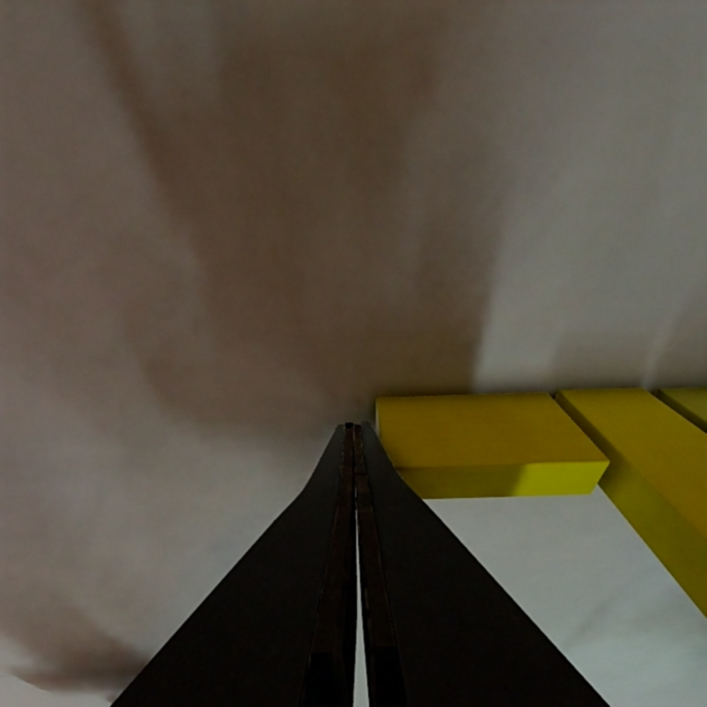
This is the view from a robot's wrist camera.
For the arm to point straight at the spot at pixel (x=399, y=43), its up/down shift in the gripper's own frame is 10cm up.
The spot at pixel (x=38, y=333) sits 10cm from the gripper's fingertips.
To center the spot at pixel (x=488, y=374) on the tool axis, the gripper moves 4cm right and 2cm up.
The gripper's remaining advance to be level with the spot at pixel (x=488, y=374) is 1cm.
The fingertips would draw even with the spot at pixel (x=399, y=43) after a forward move of 1cm.
